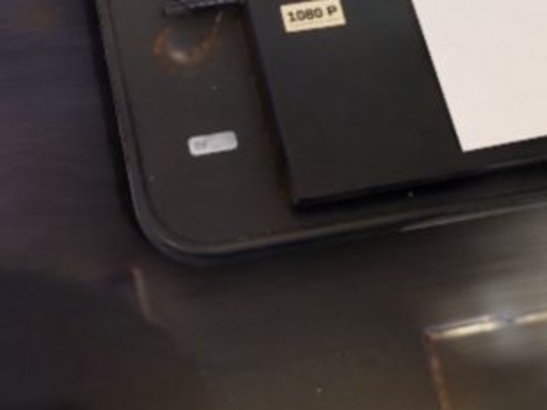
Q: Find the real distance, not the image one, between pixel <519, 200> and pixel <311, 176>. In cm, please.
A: The estimated distance from pixel <311, 176> to pixel <519, 200> is 9.2 cm.
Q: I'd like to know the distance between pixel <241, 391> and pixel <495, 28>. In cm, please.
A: Measured point to point, pixel <241, 391> and pixel <495, 28> are 18.4 cm apart.
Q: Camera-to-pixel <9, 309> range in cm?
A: Seen from the camera, pixel <9, 309> lies at a depth of 27.4 cm.
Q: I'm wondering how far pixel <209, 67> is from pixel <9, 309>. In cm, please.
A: The estimated distance from pixel <209, 67> to pixel <9, 309> is 13.4 cm.
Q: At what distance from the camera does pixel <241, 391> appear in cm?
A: The distance between the lens and pixel <241, 391> is 28.2 cm.
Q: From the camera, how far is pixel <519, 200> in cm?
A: The range from the camera to pixel <519, 200> is 30.8 cm.
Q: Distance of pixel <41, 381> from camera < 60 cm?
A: Yes.
